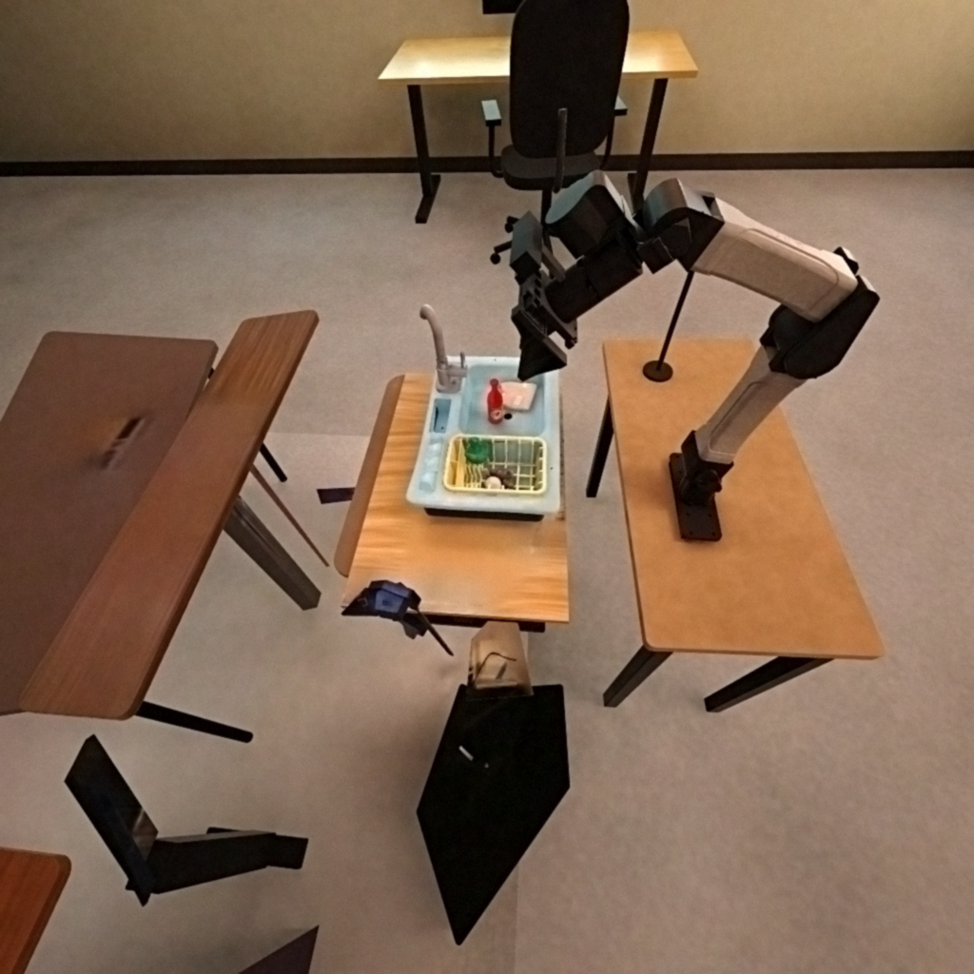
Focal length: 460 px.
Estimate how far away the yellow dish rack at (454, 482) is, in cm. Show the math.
Actual span ≈ 18.4 cm
Edges: (445, 462), (545, 466)
Apparent span = √((545 − 445)² + (466 − 462)²) = 100 px
Distance from the camera = focal length × actual span / apparent span = 460 × 18.4 / 100 = 84.6 cm
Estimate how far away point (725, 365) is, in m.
1.136
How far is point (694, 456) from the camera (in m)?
0.780
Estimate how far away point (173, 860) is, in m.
0.812
